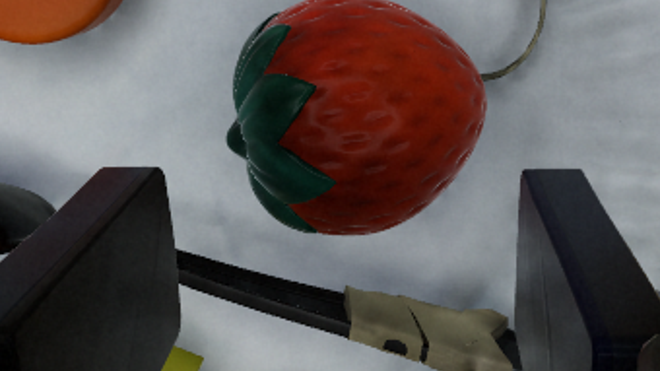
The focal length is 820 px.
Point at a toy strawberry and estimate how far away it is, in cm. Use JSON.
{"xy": [350, 119], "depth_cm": 12.2}
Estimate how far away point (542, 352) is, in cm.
7.9
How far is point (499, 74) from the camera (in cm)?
15.7
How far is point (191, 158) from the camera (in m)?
0.166
